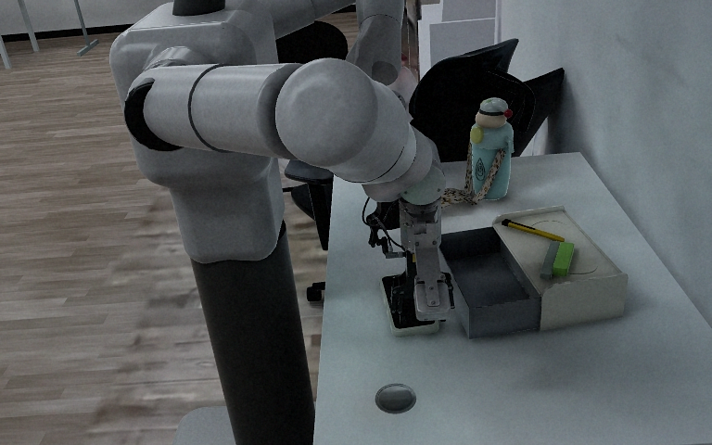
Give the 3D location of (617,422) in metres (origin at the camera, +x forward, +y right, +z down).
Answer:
(0.859, 0.343, 0.262)

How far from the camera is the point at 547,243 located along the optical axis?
1114mm

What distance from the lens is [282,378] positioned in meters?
1.191

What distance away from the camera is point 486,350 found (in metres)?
1.002

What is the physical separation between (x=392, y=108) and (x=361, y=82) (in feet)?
0.211

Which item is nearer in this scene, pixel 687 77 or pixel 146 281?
pixel 687 77

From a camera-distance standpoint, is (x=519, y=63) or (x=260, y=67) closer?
(x=260, y=67)

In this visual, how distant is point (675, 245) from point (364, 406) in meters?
0.604

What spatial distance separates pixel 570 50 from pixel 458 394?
1.036 m

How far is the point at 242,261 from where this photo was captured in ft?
3.461

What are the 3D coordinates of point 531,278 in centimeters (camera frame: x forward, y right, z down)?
(104.1, 27.9, 8.9)

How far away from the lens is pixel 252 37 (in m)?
0.885

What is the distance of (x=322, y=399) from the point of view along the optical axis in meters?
0.942

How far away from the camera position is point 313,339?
88.09 inches

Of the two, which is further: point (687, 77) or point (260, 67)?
point (687, 77)

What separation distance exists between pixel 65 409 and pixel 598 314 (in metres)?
1.694

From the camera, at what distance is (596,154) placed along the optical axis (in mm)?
1483
